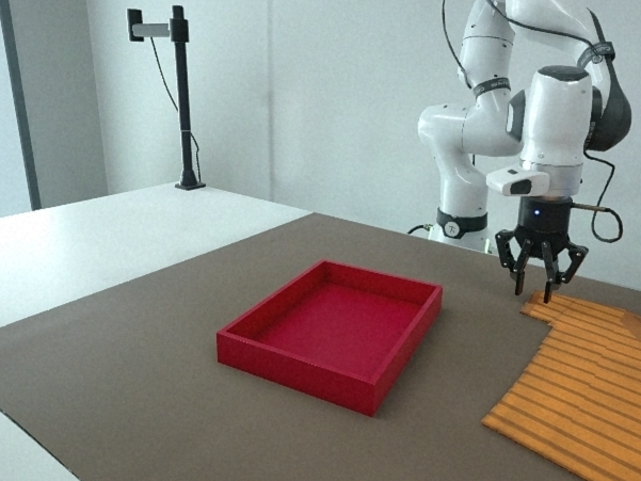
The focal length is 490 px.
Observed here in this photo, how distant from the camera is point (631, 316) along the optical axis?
755 mm

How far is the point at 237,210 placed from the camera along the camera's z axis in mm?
1271

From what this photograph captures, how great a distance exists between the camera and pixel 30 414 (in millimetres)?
549

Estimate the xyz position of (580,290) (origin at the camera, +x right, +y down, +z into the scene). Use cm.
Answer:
(46.5, 8.9, 85.0)

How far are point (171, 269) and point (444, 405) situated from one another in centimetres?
56.0

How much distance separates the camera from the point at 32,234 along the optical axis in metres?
1.08

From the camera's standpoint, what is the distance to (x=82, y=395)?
581mm

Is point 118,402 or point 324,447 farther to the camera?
point 118,402

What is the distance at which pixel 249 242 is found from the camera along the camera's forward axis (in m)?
1.05

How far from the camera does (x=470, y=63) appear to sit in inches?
40.43

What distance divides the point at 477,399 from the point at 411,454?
126 millimetres

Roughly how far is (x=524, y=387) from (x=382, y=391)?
0.583ft

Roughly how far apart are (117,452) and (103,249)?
23.42 inches

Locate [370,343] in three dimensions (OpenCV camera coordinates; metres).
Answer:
(0.071, 0.141, 0.677)

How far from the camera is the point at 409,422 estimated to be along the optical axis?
0.54 m

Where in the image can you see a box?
(356, 324)

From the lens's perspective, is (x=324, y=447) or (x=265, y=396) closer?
(x=324, y=447)

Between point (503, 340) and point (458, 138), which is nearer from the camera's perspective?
point (503, 340)
